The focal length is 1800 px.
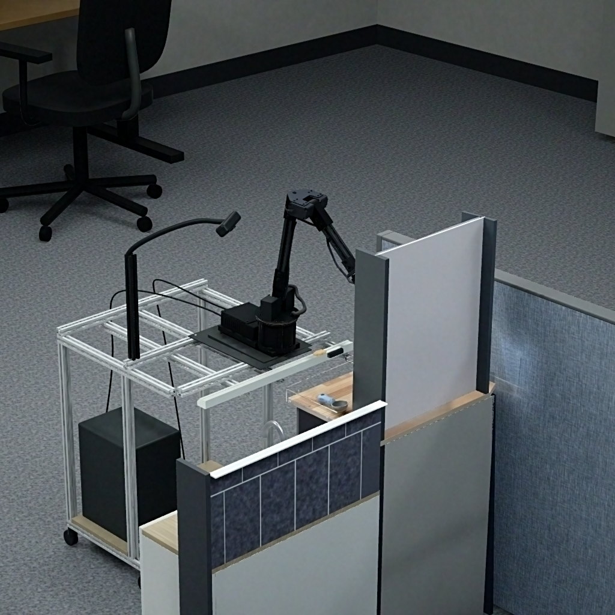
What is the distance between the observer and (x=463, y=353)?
3.95m

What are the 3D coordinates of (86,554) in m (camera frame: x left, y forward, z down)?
(0.553, 4.519, 0.618)

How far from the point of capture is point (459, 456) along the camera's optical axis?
3999mm

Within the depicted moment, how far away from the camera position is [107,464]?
436.3 centimetres

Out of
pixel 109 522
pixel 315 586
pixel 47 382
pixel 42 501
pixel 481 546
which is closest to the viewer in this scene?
pixel 315 586

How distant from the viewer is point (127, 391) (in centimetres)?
417.3

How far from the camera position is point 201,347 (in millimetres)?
4304

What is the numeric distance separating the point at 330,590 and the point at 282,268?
0.75m

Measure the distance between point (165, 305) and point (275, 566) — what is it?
7.895 feet

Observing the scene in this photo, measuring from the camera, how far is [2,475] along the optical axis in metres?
4.89

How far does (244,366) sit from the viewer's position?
4.12 m

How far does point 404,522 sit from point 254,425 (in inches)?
51.48

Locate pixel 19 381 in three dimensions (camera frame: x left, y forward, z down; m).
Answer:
(0.869, 5.442, 0.222)

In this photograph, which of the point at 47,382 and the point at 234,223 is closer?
the point at 234,223

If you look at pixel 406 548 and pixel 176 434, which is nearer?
pixel 406 548

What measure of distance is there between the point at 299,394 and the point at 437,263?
0.45m

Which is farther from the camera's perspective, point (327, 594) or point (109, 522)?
point (109, 522)

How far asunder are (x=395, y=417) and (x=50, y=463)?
4.717 feet

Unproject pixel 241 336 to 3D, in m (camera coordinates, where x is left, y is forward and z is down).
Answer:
(0.155, 4.216, 0.067)

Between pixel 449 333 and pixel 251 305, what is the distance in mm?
591

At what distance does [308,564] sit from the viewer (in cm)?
374.1

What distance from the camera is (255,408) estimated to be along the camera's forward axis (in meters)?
5.28

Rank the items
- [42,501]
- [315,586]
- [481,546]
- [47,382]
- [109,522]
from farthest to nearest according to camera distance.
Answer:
[47,382]
[42,501]
[109,522]
[481,546]
[315,586]
